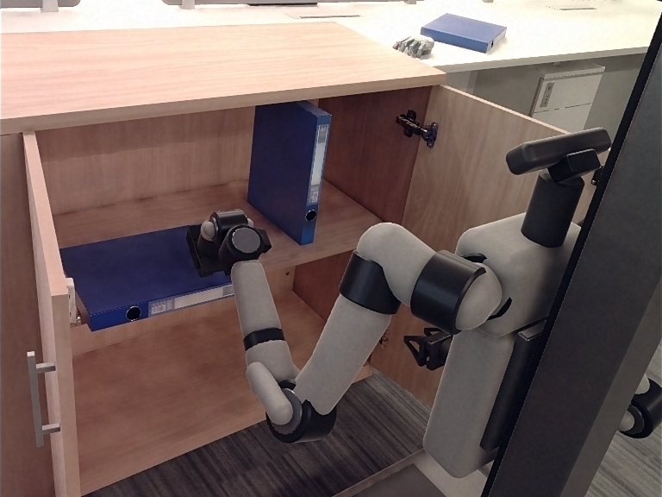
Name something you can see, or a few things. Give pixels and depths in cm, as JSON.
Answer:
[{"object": "blue folder", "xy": [458, 28], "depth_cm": 240.1}, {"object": "cabinet door", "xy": [56, 294], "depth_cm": 71.5}]

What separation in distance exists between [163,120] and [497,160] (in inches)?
30.33

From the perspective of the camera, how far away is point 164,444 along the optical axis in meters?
1.614

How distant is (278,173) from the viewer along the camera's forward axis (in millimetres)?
1622

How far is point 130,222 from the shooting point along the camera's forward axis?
1.605m

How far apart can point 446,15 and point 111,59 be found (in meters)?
1.594

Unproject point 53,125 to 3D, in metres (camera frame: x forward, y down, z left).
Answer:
(1.053, -0.185, 0.418)

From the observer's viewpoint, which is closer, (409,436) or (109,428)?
(109,428)

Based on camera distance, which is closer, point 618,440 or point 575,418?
point 575,418

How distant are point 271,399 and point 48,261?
36.7cm

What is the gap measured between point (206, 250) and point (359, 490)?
0.577 m

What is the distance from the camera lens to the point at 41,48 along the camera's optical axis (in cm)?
128.8

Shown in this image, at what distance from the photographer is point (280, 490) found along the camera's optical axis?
161.1 cm

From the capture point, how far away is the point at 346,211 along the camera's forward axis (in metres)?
1.797

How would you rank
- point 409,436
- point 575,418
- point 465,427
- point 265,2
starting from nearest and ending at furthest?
point 575,418 → point 465,427 → point 409,436 → point 265,2

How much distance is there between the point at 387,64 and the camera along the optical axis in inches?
60.03

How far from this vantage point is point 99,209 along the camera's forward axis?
1635 mm

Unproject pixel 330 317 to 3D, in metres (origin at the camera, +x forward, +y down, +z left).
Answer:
(0.960, 0.094, 0.001)
